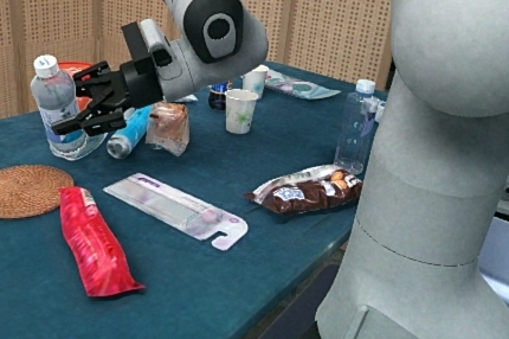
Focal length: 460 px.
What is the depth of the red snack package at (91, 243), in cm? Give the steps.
True size ≈ 5.3 cm
Endpoints: (74, 254), (111, 232)
Size in the image = √((111 − 74)² + (254 − 232)²) = 43 px
Depth = focal length × true size / size in the image = 460 × 5.3 / 43 = 56.7 cm
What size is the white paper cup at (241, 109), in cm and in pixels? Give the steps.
True size ≈ 10.2 cm
Endpoints: (241, 90), (241, 133)
Size in the image = 133 − 90 = 43 px
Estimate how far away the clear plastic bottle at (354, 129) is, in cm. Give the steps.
True size ≈ 5.1 cm
Endpoints: (342, 127), (370, 133)
Size in the image = √((370 − 342)² + (133 − 127)²) = 29 px
Depth = focal length × true size / size in the image = 460 × 5.1 / 29 = 80.9 cm
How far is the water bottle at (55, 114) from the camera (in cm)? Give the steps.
True size ≈ 5.5 cm
Endpoints: (42, 119), (79, 106)
Size in the image = √((79 − 42)² + (119 − 106)²) = 39 px
Depth = focal length × true size / size in the image = 460 × 5.5 / 39 = 64.9 cm
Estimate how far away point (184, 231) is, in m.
0.653
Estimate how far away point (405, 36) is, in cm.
28.7
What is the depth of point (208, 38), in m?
0.618
